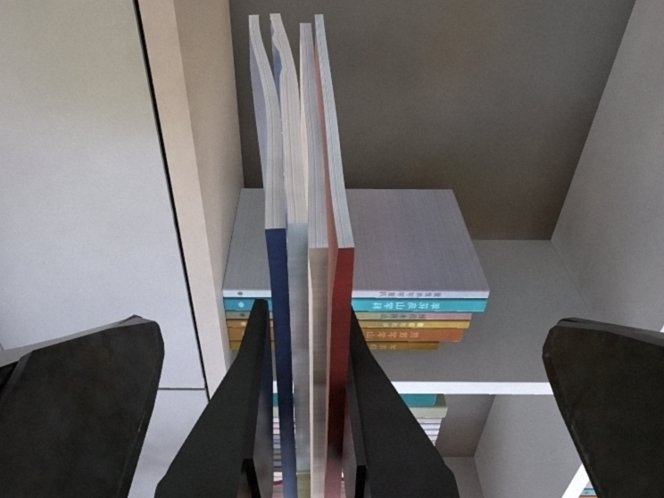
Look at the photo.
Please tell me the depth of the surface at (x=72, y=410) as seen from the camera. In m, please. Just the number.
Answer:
0.078
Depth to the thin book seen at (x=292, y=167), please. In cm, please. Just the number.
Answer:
15.2
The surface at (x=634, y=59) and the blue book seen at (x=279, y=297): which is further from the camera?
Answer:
surface at (x=634, y=59)
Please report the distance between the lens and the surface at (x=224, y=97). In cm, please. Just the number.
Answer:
47.4
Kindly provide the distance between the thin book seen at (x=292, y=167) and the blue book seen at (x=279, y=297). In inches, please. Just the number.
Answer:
1.4
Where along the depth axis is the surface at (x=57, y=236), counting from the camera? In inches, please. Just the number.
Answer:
15.3
